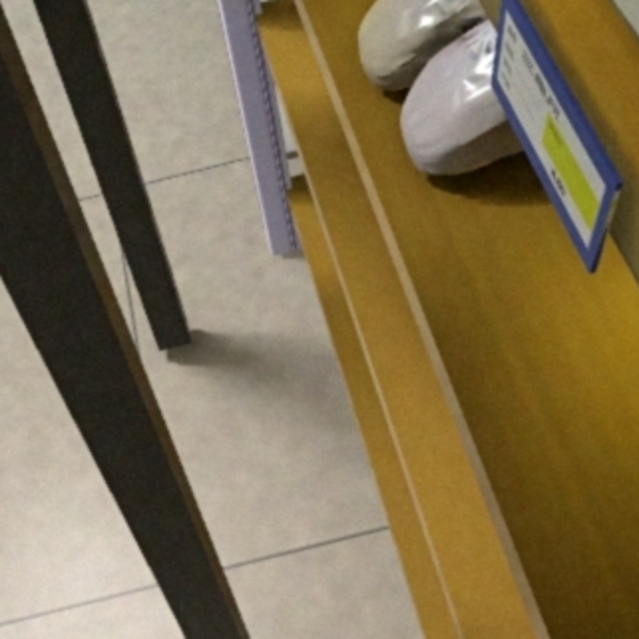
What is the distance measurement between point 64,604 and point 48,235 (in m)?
0.79

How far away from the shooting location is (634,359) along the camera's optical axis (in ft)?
1.74

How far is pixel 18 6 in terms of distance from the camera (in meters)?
1.84

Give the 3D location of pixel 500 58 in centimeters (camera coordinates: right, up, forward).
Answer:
(4.7, 6.8, 28.7)

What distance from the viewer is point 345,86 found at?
2.165ft

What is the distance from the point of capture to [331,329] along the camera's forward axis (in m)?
1.23

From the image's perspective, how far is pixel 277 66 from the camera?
1.09 metres

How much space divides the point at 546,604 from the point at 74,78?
0.71 metres

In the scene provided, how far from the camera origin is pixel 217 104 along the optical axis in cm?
164.3

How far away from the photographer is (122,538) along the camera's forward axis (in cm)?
124.1

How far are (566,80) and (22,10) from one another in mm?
1741

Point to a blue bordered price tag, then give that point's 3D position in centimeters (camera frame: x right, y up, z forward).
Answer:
(580, 192), at (5.9, 3.0, 25.5)

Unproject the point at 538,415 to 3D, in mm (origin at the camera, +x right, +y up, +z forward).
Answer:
(99, -43, 518)

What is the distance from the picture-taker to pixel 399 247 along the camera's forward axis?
58.3 centimetres

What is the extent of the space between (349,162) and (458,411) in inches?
19.96
